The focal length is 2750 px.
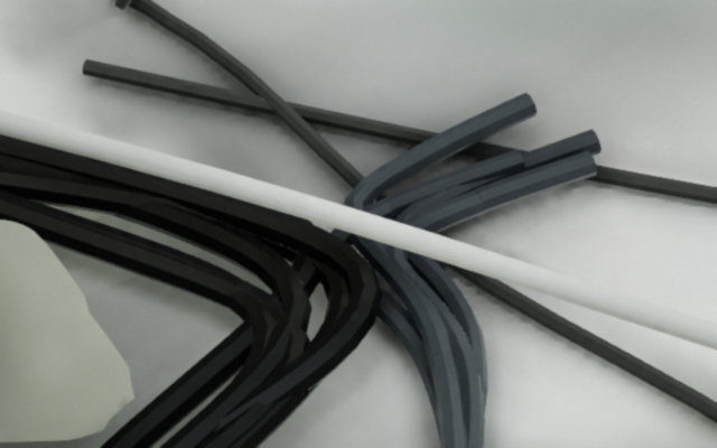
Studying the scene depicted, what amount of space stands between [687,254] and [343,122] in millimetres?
104

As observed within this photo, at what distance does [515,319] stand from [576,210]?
41 millimetres

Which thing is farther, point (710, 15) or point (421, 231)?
point (710, 15)

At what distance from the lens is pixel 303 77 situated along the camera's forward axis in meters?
0.786

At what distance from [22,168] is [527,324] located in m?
0.145

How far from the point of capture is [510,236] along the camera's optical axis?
74.3 cm

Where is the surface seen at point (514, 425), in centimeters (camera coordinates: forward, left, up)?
(70.2, -4.0, -5.1)

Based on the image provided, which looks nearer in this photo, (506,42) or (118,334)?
(118,334)

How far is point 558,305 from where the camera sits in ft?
2.384

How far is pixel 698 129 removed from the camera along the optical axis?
764 mm

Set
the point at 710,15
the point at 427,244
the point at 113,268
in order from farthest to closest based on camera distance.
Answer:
the point at 710,15 > the point at 113,268 > the point at 427,244

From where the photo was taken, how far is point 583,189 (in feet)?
2.468

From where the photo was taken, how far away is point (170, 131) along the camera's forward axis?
0.776 m

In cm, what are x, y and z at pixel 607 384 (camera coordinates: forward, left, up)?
(70.8, -6.4, -4.1)

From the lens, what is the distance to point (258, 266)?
0.725 m

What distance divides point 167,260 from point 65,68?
9.4cm

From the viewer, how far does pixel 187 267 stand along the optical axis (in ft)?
2.377
